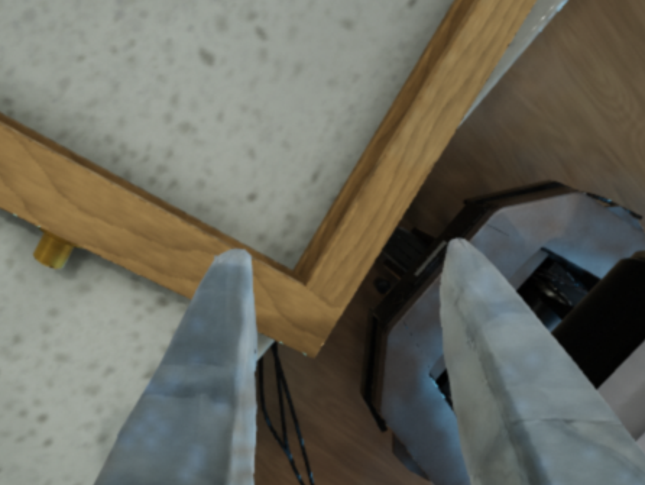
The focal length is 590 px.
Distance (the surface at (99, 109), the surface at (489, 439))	5.1 in
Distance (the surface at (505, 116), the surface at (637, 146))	11.8 in
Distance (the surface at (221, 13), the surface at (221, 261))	3.5 in
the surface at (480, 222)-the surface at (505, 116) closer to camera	the surface at (480, 222)
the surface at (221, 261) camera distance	3.8 in
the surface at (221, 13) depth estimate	6.4 in
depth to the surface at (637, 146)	46.1 in
